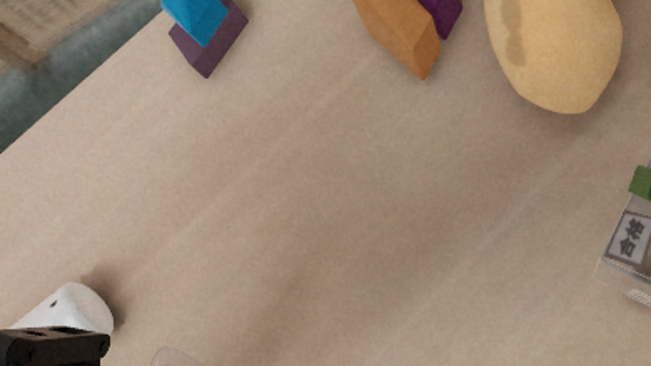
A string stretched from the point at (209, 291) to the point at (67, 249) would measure 13.0 cm.
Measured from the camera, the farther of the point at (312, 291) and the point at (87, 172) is the point at (87, 172).
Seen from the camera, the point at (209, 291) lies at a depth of 58.0 cm.
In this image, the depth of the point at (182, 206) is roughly 60.7 cm.
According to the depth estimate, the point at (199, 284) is 58.4 cm from the camera.
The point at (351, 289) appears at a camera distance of 54.8 cm.
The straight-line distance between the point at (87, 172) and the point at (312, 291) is 22.6 cm.
